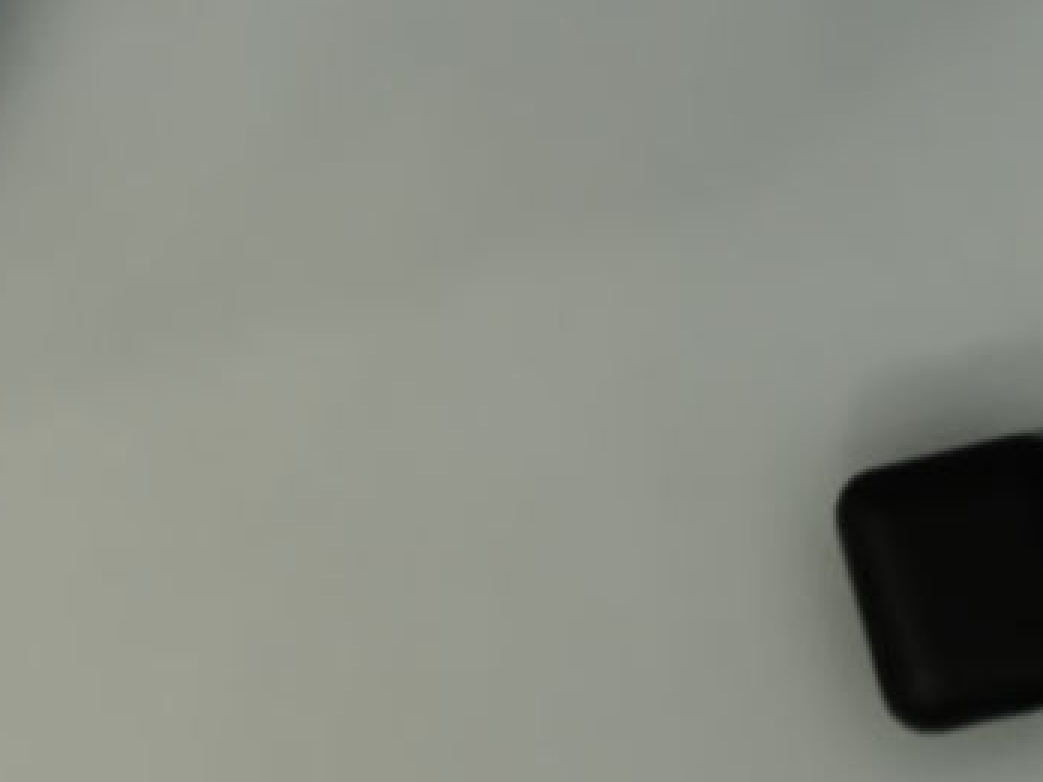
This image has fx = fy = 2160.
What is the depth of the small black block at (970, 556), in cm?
17.2
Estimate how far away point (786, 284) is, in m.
0.190
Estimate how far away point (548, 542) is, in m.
0.189
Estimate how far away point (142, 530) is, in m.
0.192
